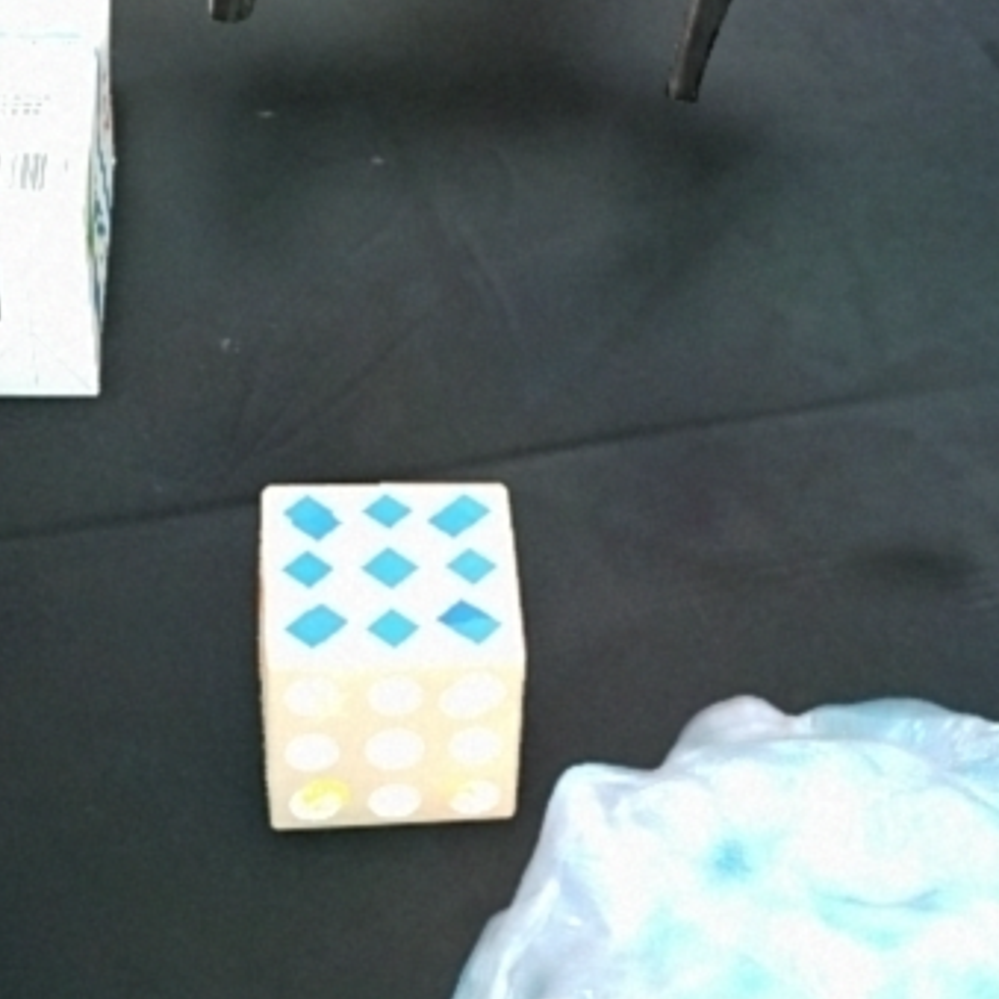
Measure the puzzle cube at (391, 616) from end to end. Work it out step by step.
Real size ~ 7.6 cm
Opposite edges: (391, 486), (391, 821)
Apparent size = 821 - 486 = 335 px
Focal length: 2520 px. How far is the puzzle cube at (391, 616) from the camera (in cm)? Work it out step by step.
Depth = focal length * real size / apparent size = 2520 * 7.6 / 335 = 57.2 cm
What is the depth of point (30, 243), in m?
0.648
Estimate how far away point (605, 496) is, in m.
0.662
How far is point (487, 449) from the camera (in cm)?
67.4
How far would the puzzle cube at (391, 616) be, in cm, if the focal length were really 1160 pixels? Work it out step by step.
Depth = focal length * real size / apparent size = 1160 * 7.6 / 335 = 26.3 cm
